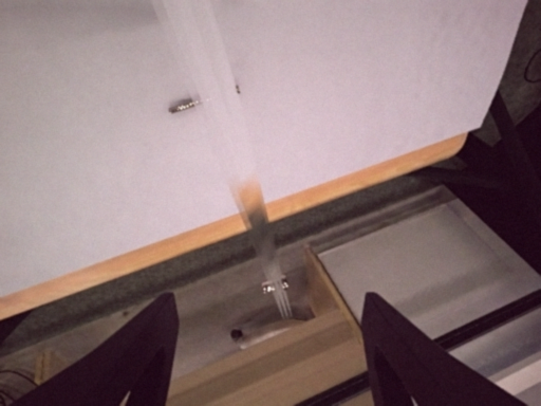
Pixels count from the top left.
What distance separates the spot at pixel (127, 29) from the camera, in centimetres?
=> 29 centimetres.
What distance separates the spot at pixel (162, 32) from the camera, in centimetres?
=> 30 centimetres.
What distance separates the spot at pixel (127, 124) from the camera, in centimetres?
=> 34 centimetres.
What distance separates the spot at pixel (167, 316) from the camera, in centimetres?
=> 10 centimetres.
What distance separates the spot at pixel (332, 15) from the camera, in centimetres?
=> 35 centimetres.
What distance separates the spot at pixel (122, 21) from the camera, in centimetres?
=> 29 centimetres.
